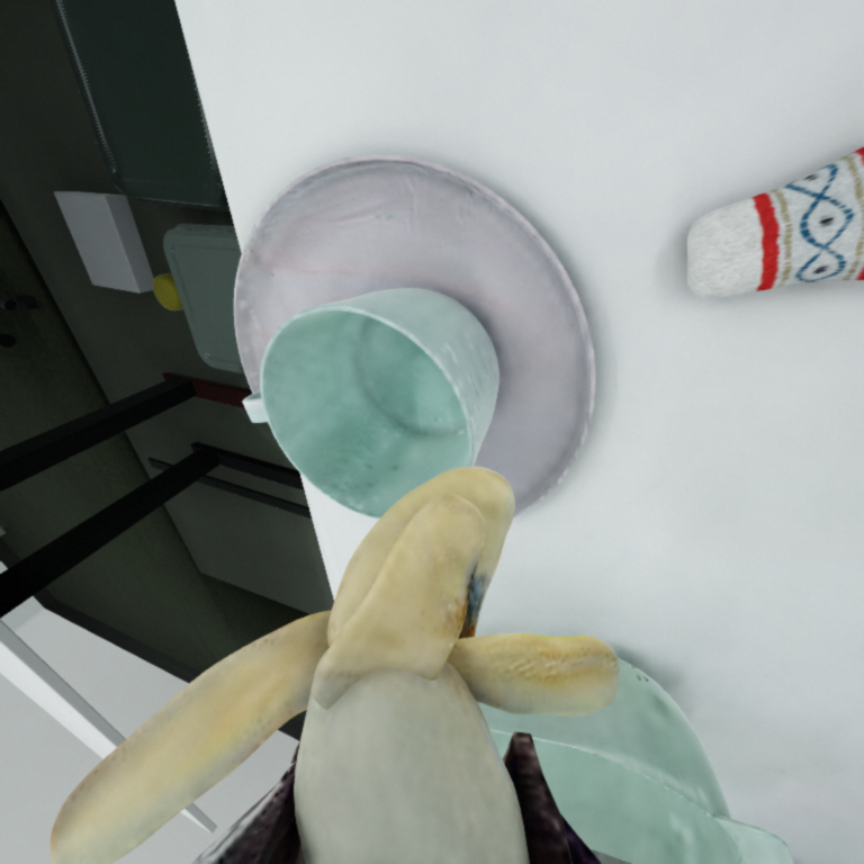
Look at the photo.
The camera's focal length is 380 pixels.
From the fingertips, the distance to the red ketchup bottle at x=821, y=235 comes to 8 in.
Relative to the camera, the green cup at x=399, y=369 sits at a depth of 11 in.
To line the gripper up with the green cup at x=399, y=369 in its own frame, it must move 4 in up.
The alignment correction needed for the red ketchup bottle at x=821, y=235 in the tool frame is 6 in right and 6 in up.
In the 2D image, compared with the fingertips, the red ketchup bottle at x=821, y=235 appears higher.
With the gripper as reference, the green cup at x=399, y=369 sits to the left.
